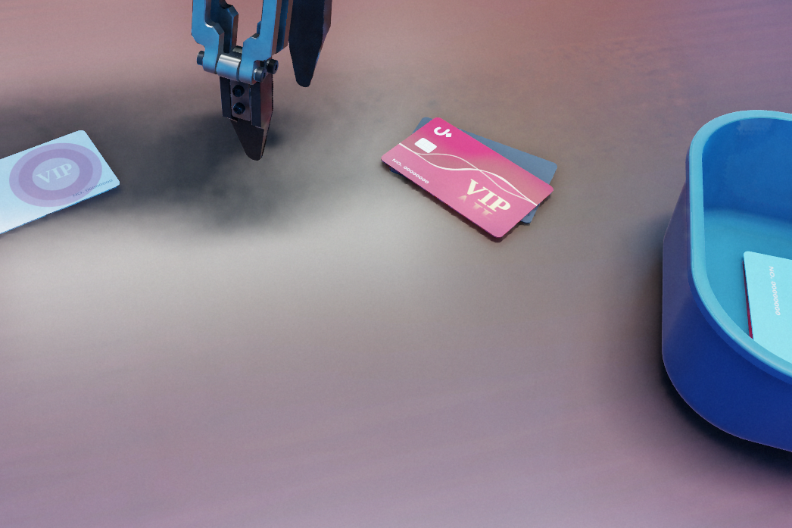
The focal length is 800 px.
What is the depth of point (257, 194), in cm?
44.8
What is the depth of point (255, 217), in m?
0.44
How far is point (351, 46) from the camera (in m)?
0.54
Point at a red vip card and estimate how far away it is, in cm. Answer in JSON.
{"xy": [471, 173], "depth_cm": 45.6}
